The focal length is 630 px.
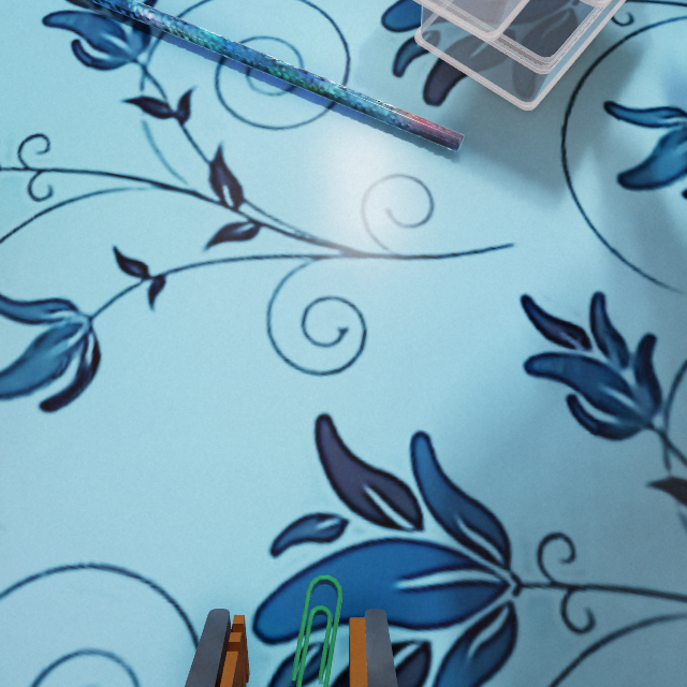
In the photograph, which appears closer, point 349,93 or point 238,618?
point 238,618

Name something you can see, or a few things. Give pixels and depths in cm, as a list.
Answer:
- pen (305,78): 18.0 cm
- green paper clip (330,664): 13.5 cm

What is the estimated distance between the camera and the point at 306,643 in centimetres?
13.7

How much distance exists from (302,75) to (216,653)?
14.8cm

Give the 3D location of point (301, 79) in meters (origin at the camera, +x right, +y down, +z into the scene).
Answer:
(-0.012, -0.075, 0.180)

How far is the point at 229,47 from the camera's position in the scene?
0.183 meters

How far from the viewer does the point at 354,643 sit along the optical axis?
0.115 m

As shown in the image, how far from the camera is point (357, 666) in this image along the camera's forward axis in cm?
11.0

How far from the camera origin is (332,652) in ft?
0.447

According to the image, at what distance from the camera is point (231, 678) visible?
0.352 ft

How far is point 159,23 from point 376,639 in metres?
0.175

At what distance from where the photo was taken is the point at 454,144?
0.174 m

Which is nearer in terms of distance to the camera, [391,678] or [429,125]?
[391,678]

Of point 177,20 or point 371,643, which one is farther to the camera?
point 177,20

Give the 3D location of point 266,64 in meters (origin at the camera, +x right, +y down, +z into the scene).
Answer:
(-0.022, -0.080, 0.181)

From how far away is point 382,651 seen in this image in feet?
0.370

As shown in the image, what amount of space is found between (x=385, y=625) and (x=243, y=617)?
0.088ft
